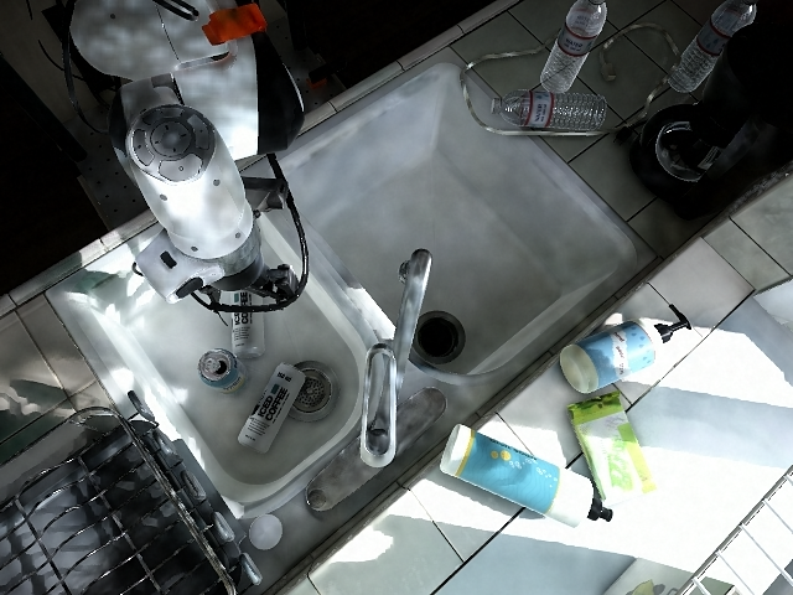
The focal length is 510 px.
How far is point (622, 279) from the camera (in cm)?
85.3
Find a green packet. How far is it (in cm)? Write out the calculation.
Location: (595, 425)
Opposite edges: (586, 457), (635, 438)
Span in pixels = √((635 − 586)² + (457 − 438)²) = 53 px
True span ≈ 7.1 cm
Depth = focal length × true span ÷ span in pixels = 510 × 7.1 ÷ 53 = 68.3 cm
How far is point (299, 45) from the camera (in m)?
1.159
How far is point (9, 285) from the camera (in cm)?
172.3
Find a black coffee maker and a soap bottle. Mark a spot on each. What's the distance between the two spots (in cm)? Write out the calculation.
Black coffee maker: pixel (758, 68), depth ≈ 67.8 cm
Soap bottle: pixel (630, 336), depth ≈ 65.8 cm
Offset in the image plane ≈ 40.1 cm
Depth offset = 67.8 − 65.8 = 2.0 cm
Straight-line distance = √(offset in the image plane² + depth offset²) = √(40.1² + 2.0²) = 40.1 cm
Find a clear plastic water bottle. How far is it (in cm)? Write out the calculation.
Location: (514, 104)
Opposite edges: (500, 106), (605, 113)
Span in pixels = √((605 − 500)² + (113 − 106)²) = 105 px
True span ≈ 18.5 cm
Depth = focal length × true span ÷ span in pixels = 510 × 18.5 ÷ 105 = 89.9 cm
